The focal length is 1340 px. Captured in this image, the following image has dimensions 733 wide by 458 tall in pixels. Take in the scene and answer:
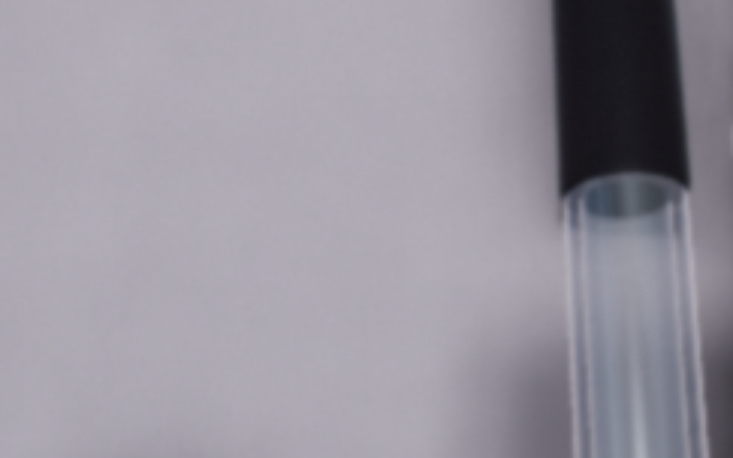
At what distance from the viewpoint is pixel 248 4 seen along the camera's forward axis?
10.8 centimetres

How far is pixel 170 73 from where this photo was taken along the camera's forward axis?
10.4 cm

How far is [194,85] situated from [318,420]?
2.8cm

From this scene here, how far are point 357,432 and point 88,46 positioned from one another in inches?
1.43

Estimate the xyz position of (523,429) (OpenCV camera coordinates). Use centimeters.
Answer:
(1.1, 1.5, 9.6)

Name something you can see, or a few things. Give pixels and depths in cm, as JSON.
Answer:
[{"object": "clear pen barrel", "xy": [619, 179], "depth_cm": 9.4}]

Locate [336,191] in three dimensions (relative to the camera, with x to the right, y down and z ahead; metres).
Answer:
(-0.002, -0.003, 0.102)

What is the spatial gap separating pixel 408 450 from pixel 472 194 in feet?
0.069

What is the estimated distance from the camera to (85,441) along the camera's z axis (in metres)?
0.092

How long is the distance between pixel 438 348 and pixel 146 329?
0.021m

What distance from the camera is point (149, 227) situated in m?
0.099

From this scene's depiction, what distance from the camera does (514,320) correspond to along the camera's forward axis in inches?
3.91

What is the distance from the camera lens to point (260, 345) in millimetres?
96

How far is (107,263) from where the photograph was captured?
3.83 inches

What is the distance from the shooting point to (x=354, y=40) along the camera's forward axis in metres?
0.107
